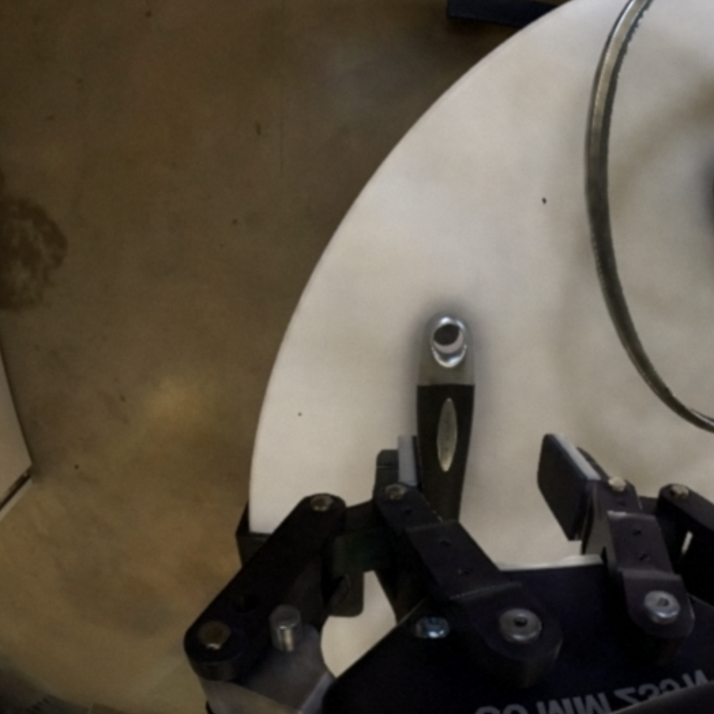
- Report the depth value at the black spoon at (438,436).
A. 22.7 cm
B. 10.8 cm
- A
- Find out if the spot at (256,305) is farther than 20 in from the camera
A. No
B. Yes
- B
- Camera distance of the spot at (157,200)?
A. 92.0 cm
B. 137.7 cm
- A
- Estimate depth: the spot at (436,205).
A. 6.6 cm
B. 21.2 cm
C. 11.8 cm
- B
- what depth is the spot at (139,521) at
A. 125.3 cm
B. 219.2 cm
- A
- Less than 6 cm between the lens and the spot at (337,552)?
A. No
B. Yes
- A
